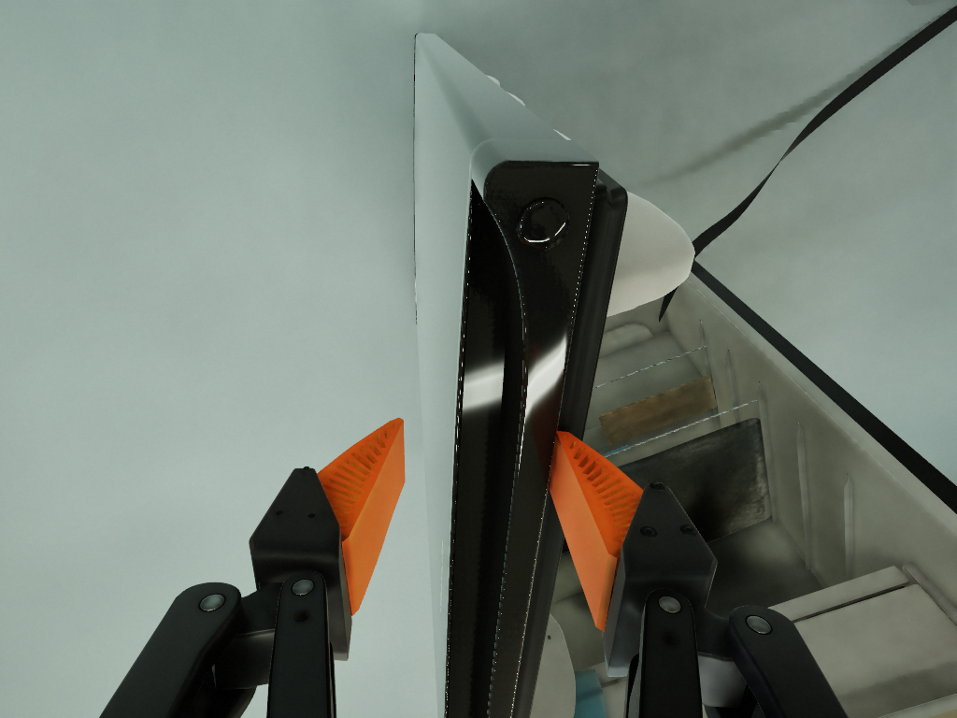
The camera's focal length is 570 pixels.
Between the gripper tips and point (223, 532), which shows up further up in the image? the gripper tips
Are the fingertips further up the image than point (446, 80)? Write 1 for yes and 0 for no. 0
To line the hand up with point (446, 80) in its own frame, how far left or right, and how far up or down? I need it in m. 0.017 m left / 0.120 m up
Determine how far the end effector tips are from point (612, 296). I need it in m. approx. 0.073 m
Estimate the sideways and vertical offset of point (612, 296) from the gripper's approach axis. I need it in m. 0.048 m right / 0.046 m up
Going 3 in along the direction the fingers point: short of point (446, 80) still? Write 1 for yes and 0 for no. 1
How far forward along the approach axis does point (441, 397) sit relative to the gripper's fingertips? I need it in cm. approx. 9.6 cm
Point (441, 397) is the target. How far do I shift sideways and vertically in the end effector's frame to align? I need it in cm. 1.9 cm left / 2.9 cm down
